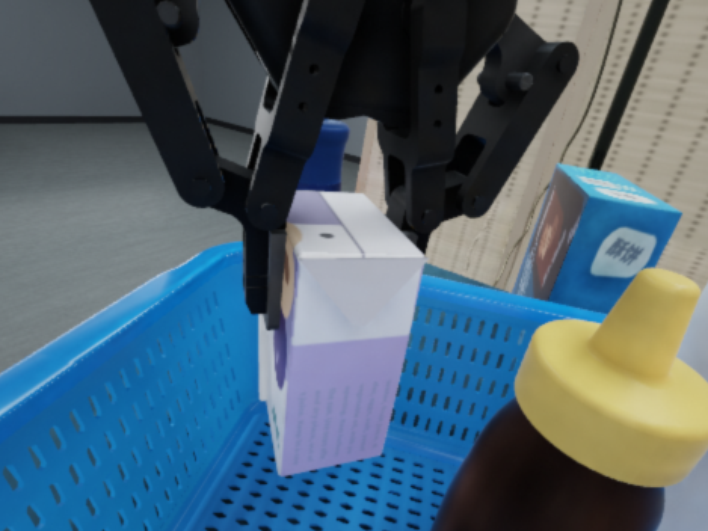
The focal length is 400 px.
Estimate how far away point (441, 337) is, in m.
0.23
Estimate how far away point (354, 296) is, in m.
0.11
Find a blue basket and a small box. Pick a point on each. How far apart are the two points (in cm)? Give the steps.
Blue basket: pixel (6, 420), depth ≈ 11.6 cm
Small box: pixel (316, 370), depth ≈ 12.5 cm
Offset in the image plane ≈ 9.1 cm
Depth offset = 12.5 - 11.6 = 0.9 cm
Straight-line distance = √(offset in the image plane² + depth offset²) = √(9.1² + 0.9²) = 9.1 cm
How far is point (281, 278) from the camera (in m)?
0.13
